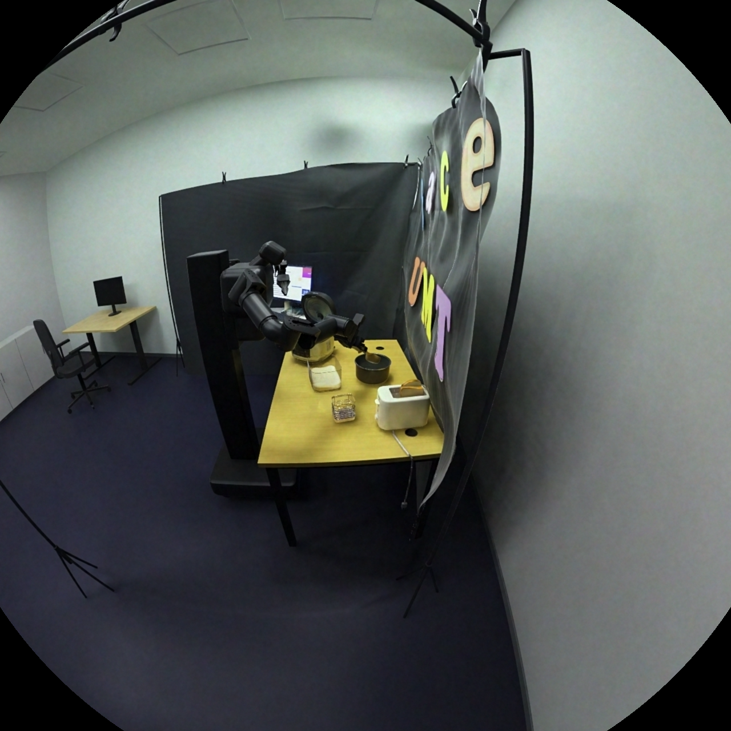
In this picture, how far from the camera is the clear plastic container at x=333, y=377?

The camera is 1.55 metres from the clear plastic container at x=333, y=377.

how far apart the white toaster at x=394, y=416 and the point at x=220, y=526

Straight line: 1.29 metres.

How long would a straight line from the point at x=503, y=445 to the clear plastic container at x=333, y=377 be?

Approximately 1.01 metres.

